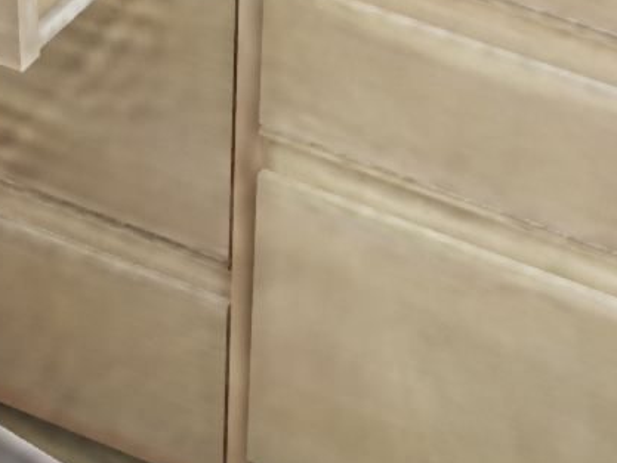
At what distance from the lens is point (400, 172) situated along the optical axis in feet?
4.68

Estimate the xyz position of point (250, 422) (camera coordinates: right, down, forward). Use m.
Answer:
(-0.041, 0.136, 1.630)

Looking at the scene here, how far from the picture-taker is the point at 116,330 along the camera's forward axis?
1655 millimetres

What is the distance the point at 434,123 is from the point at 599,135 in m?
0.11

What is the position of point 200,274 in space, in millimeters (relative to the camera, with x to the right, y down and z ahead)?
(-75, 30, 1601)

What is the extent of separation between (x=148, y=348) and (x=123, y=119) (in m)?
0.20

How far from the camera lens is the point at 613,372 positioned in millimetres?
1435

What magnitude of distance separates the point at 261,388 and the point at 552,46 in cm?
38.9

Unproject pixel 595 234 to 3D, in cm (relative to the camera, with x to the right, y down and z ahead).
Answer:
(17.3, 0.2, 137.9)

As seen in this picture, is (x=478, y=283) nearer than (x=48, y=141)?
Yes

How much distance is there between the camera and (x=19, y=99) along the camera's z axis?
156.8 cm

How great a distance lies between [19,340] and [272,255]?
27.8 centimetres

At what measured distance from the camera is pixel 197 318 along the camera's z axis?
63.28 inches

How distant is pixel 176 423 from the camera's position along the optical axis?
1682 mm

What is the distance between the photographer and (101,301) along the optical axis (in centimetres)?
164.5

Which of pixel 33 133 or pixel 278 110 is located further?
pixel 33 133

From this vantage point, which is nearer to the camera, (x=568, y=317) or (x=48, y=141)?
(x=568, y=317)

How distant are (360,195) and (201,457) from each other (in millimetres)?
308

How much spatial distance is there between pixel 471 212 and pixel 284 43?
0.16 meters

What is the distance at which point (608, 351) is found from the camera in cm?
142.7

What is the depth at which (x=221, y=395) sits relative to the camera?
1.64 m
